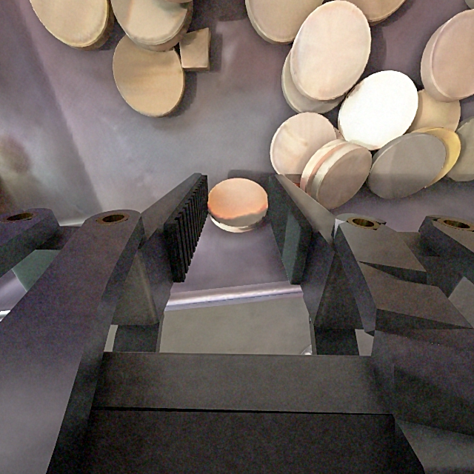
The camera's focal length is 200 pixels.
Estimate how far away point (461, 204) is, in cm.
10.5
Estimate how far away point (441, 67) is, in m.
0.092
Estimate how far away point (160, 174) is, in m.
0.122
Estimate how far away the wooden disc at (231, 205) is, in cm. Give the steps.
True span ≈ 3.3 cm
Edges: (207, 205), (267, 205)
Span in pixels = 267 - 207 = 60 px
Distance from the camera = focal length × true span / span in pixels = 200 × 3.3 / 60 = 11.0 cm
